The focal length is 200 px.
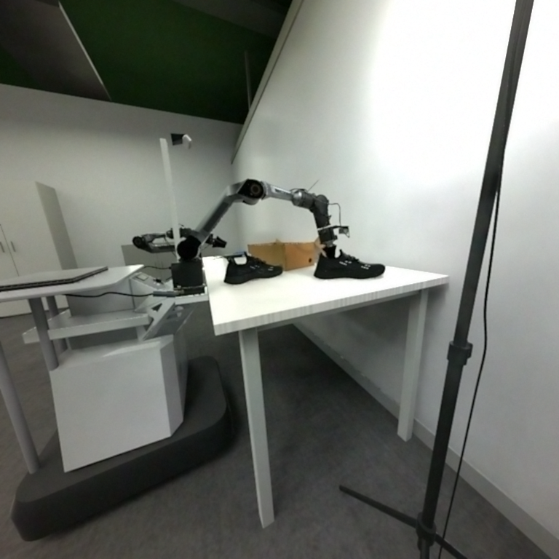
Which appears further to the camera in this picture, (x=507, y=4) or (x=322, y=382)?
(x=322, y=382)

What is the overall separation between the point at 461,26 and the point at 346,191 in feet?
2.02

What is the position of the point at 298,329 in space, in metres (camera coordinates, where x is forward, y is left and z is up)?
(1.957, -0.184, -0.493)

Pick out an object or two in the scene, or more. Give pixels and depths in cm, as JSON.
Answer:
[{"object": "black shoe", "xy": [256, 266], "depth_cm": 78.4}]

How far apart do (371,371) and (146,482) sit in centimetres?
111.2

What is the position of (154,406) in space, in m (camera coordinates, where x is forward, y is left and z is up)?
(0.741, 0.468, -0.476)

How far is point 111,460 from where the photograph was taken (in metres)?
0.69

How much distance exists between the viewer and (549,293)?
19.97 inches

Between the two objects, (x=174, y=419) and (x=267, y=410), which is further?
(x=267, y=410)

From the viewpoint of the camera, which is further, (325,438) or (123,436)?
(325,438)

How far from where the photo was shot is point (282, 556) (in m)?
0.58

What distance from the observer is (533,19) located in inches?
18.67

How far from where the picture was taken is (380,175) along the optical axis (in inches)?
35.99

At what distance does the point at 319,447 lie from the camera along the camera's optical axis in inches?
34.46

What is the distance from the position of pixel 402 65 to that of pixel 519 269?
0.84 metres

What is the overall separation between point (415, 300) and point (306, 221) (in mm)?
1050

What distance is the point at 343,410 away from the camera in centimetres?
104.9

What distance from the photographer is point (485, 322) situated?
1.055 feet
